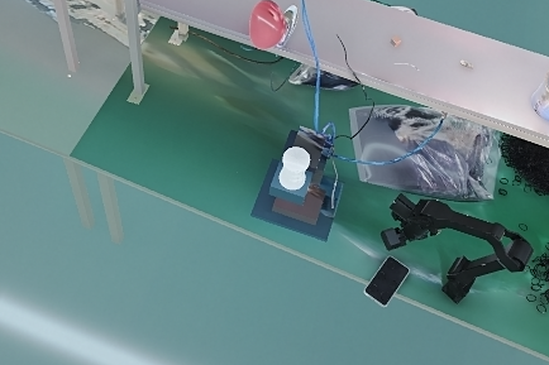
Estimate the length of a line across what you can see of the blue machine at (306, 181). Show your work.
Real size ≈ 26.1 cm
Opposite edges: (268, 168), (341, 193)
Apparent size = √((341 − 268)² + (193 − 168)²) = 77 px
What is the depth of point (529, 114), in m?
1.985
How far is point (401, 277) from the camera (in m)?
2.113
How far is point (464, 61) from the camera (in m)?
2.058
